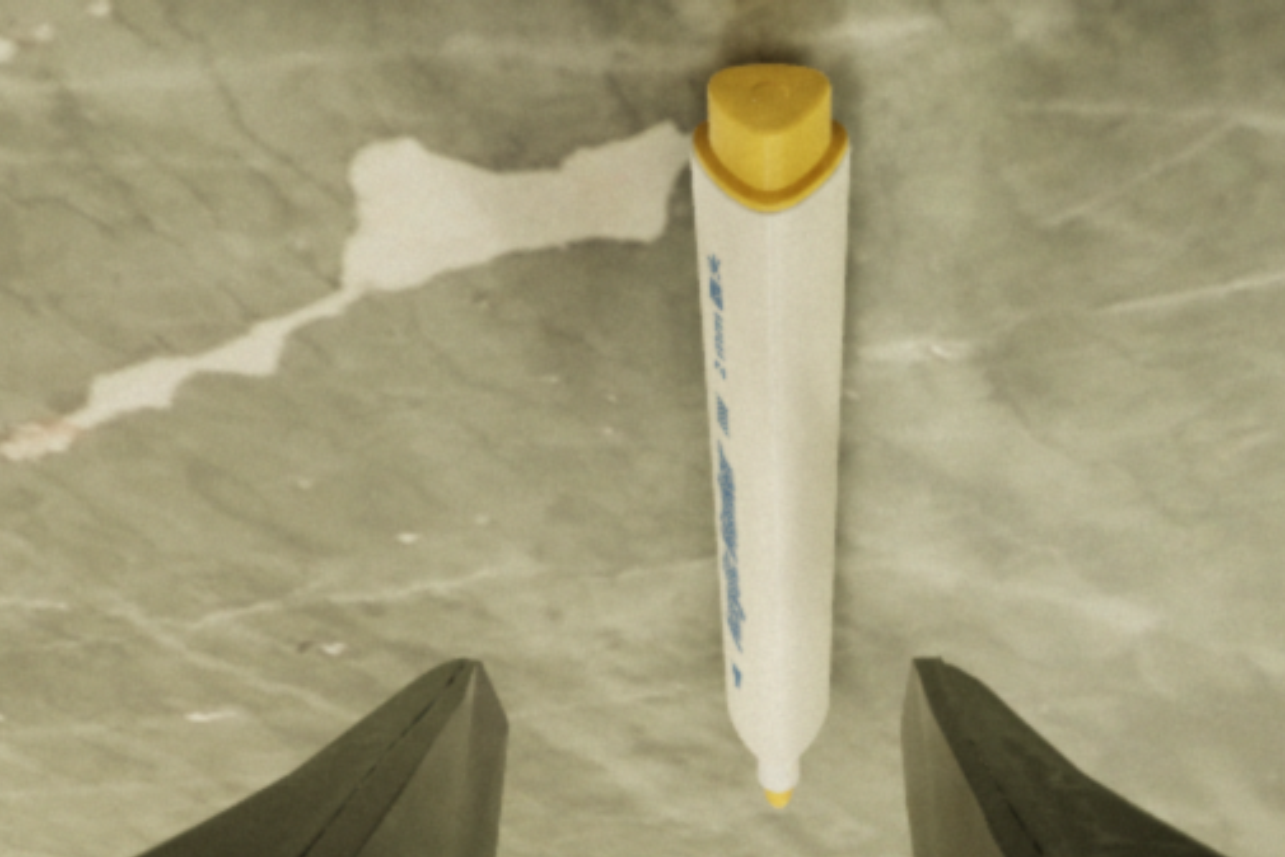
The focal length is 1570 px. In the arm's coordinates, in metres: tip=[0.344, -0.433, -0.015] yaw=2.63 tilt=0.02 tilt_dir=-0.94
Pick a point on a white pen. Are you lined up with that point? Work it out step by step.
White pen: at (784, 260)
Where the gripper would land: (710, 436)
Gap right in the image ≈ 0.008 m
Gap up in the image ≈ 0.031 m
Image right, in the arm's axes = (cos(yaw), sin(yaw)) = (cos(2.63), sin(2.63)) = (-0.872, 0.490)
Image up, in the arm's axes = (-sin(yaw), cos(yaw)) = (-0.490, -0.872)
Move = gap right × image right + gap up × image up = 0.008 × (-0.872, 0.490) + 0.031 × (-0.490, -0.872) = (-0.022, -0.023) m
Target = tip + move = (0.344, -0.433) + (-0.022, -0.023) = (0.322, -0.456) m
Distance to move = √((-0.022)² + (-0.023)²) = 0.032 m
Lined up (within 0.02 m)? 0.032 ≥ 0.02, so no
